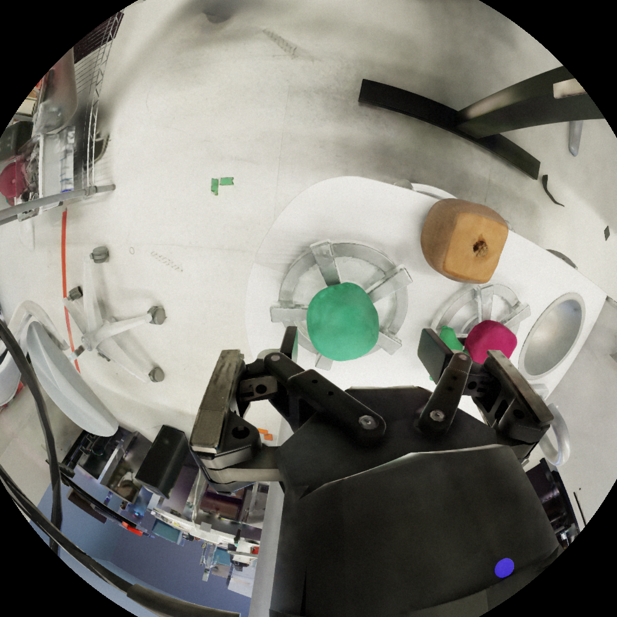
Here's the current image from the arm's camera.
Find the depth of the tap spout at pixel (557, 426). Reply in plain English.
Along the camera's viewing axis, the tap spout at pixel (557, 426) is 0.158 meters out.
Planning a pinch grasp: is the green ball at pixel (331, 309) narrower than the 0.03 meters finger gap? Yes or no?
no
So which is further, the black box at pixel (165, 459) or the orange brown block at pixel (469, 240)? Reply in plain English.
Comparing how far the black box at pixel (165, 459) and the orange brown block at pixel (469, 240) are from the camera, the farther is the black box.
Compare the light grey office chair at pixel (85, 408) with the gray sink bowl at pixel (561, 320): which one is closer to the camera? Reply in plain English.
Checking the light grey office chair at pixel (85, 408) against the gray sink bowl at pixel (561, 320), the one with less depth is the gray sink bowl.
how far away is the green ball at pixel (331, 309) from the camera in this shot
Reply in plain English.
The green ball at pixel (331, 309) appears at a camera distance of 0.180 meters.
